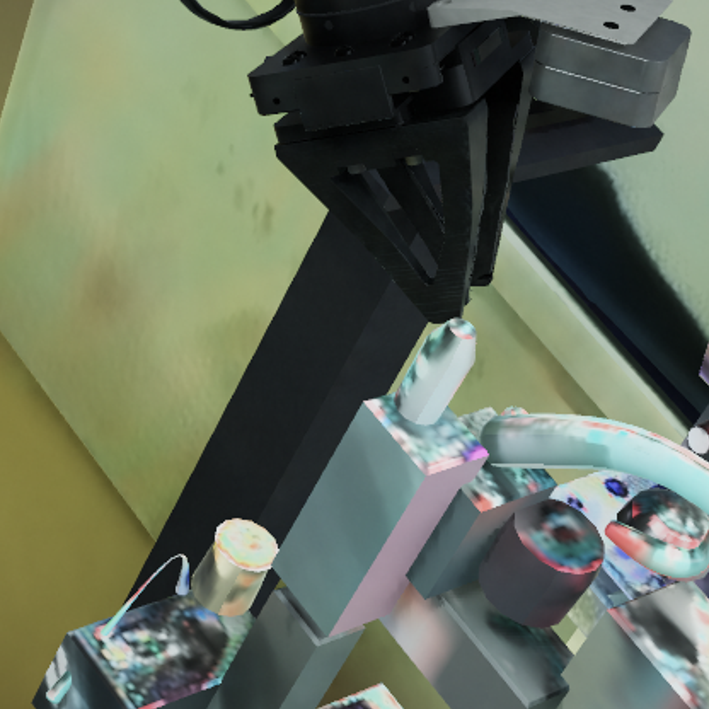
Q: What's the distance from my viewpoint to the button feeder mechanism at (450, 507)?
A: 634 millimetres
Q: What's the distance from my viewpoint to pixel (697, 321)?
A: 2380 millimetres
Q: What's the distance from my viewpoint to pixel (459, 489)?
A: 630 millimetres
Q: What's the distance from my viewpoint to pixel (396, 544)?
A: 631 millimetres
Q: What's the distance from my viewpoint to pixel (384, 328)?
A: 1362 millimetres
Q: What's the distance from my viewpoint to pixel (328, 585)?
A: 645 millimetres
